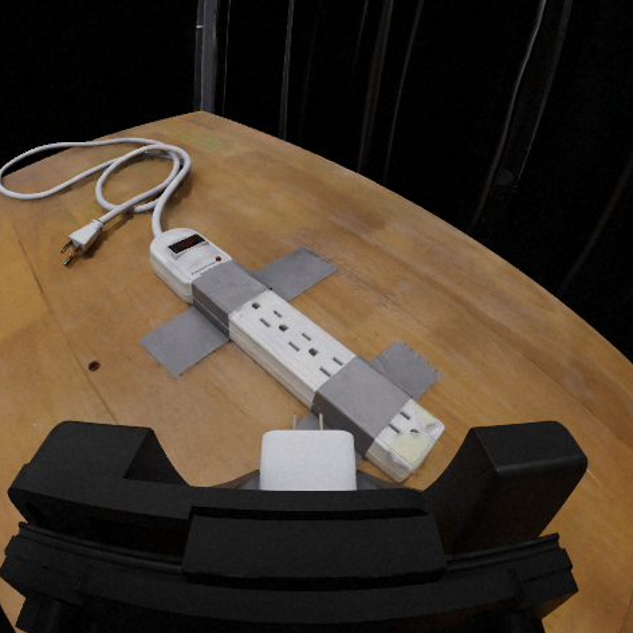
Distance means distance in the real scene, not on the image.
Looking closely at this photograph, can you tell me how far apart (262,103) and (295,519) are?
81.0 cm

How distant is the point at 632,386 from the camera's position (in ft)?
1.043

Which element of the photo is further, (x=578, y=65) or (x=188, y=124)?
(x=188, y=124)

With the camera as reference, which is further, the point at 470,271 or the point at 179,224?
the point at 470,271

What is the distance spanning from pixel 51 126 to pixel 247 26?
16.33 inches

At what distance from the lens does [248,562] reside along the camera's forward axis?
0.104 feet

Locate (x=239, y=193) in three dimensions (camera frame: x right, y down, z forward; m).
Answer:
(-0.095, -0.155, 0.434)

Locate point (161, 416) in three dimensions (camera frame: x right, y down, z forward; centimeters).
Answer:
(-10.3, 6.5, 21.9)

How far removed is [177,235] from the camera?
0.303m

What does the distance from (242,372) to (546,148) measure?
420 millimetres

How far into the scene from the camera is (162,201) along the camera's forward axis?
359 millimetres

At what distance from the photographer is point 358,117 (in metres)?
0.557

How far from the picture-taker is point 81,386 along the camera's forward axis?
221 mm

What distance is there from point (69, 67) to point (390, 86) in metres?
0.562

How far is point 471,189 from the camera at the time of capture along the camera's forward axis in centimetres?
46.3

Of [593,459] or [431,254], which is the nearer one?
[593,459]

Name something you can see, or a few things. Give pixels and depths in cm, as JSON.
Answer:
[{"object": "white power cord", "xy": [81, 247], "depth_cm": 30.4}, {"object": "duct tape", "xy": [197, 337], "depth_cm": 26.8}, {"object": "white power strip", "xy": [271, 327], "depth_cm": 25.1}]

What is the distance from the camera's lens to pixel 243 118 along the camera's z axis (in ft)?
2.296
